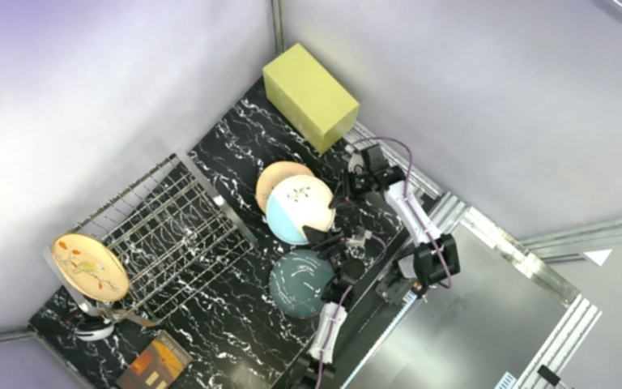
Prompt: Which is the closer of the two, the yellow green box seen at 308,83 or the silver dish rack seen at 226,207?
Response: The silver dish rack

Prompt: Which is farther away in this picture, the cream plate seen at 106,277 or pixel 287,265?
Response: Pixel 287,265

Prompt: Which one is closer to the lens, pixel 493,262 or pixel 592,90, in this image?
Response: Pixel 592,90

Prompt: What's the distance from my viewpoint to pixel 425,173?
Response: 1.61 m

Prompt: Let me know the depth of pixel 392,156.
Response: 1.58 m

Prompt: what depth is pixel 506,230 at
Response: 1.52 m

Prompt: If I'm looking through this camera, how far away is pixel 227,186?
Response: 1.52 m

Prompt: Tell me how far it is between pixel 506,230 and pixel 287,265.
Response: 0.74 m

